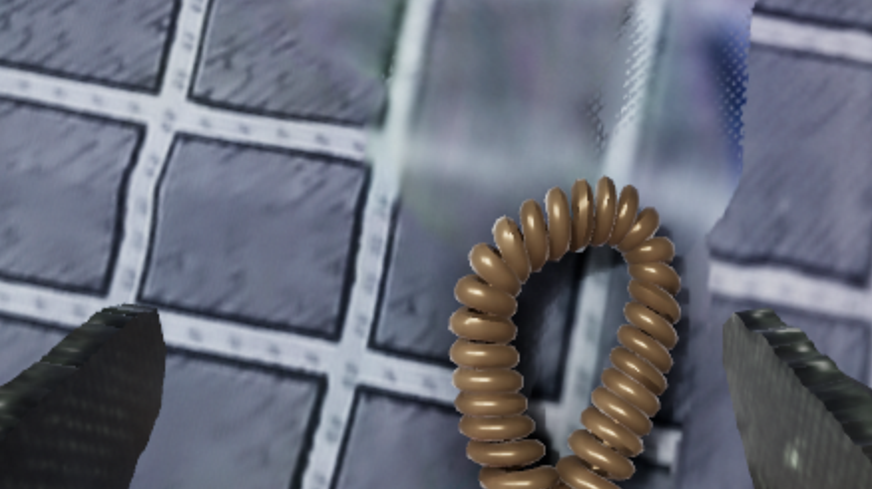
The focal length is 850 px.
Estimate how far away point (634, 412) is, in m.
0.137
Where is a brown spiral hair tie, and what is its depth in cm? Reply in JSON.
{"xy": [622, 229], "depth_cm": 14.0}
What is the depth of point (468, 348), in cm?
13.9
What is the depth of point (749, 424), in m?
0.074
